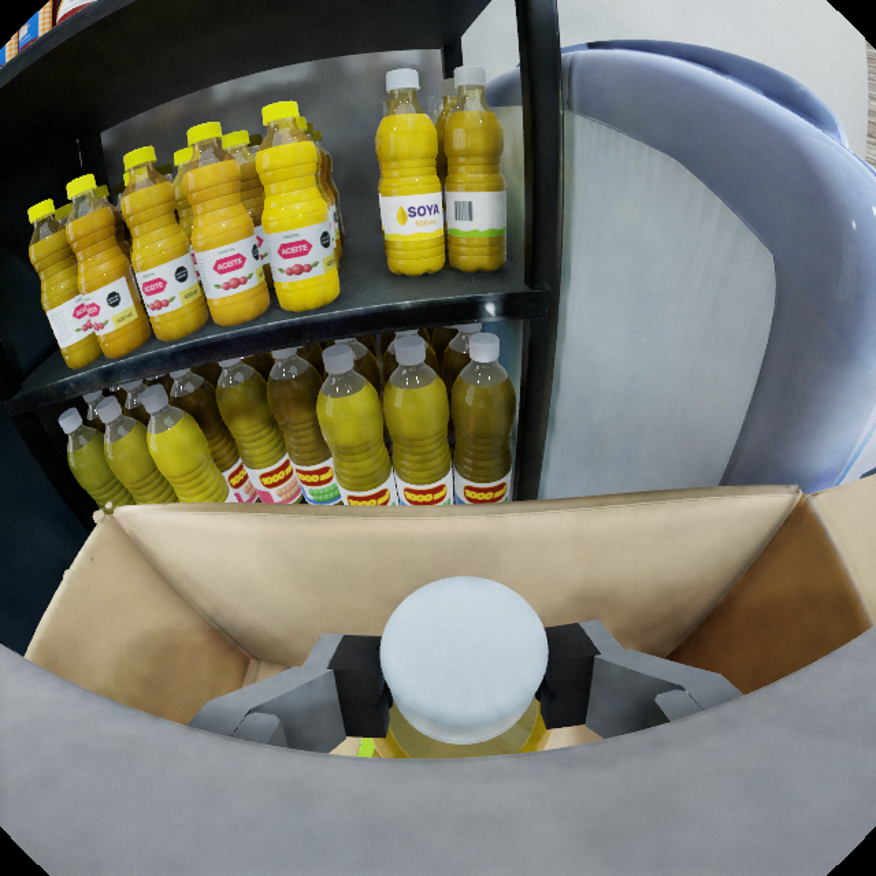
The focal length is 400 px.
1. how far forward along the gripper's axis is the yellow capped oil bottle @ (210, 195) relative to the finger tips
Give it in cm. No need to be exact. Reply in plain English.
Roughly 18 centimeters.
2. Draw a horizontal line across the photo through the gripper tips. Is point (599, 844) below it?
Yes.
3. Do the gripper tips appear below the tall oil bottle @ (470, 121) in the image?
Yes.
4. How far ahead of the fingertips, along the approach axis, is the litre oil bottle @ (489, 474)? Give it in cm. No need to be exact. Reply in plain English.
Close to 42 centimeters.
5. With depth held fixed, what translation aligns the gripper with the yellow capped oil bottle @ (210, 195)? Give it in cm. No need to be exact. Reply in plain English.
Move 20 centimeters to the left and 25 centimeters up to align with the yellow capped oil bottle @ (210, 195).
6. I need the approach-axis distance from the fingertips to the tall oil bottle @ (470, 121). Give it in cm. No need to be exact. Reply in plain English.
It's 22 centimeters.
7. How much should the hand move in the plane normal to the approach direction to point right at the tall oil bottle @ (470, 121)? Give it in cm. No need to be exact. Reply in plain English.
That's 2 centimeters to the right and 35 centimeters up.
